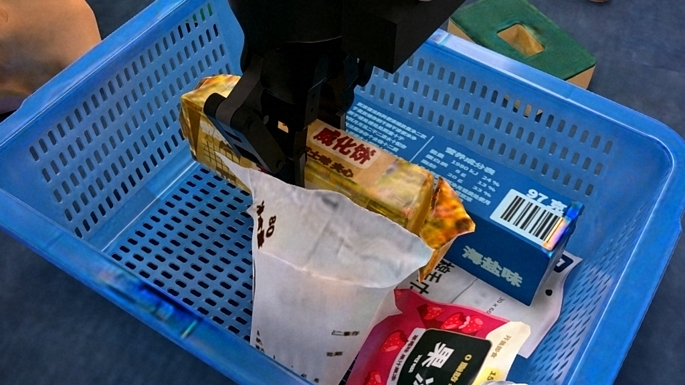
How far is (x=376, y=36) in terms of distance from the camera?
0.310 metres

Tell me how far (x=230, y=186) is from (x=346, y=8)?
0.278 metres

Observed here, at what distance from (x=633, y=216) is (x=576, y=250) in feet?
0.249

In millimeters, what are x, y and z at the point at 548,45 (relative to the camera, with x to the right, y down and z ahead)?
(162, -116, 628)

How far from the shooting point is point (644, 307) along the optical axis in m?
0.389

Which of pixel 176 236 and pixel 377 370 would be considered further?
pixel 176 236

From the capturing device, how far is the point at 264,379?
36.0cm

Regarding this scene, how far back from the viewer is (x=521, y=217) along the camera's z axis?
460mm

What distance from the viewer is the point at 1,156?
1.452 feet

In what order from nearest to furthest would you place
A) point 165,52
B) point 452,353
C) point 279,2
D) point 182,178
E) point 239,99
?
point 279,2, point 239,99, point 452,353, point 165,52, point 182,178

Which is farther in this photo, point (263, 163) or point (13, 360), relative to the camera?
point (13, 360)

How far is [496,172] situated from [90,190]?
11.07 inches

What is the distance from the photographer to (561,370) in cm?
38.2

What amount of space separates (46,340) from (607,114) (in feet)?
1.193

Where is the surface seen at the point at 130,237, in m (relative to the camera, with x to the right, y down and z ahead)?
(-0.142, 0.030, 0.532)

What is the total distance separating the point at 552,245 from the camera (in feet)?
1.470

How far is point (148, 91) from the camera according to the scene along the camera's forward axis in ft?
1.722
